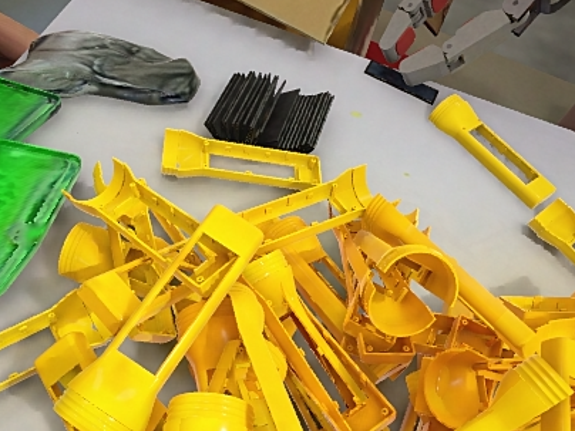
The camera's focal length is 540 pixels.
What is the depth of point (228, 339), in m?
0.367
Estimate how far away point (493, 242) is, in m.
0.571
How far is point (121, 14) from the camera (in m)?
0.652
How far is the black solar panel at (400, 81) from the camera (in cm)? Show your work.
Actual size ≈ 9.5 cm
Edge pixels: (367, 65), (435, 98)
Size in pixels = √((435 − 367)² + (98 − 65)²) = 76 px
Depth = focal length × actual size / size in pixels = 540 × 9.5 / 76 = 67.5 cm
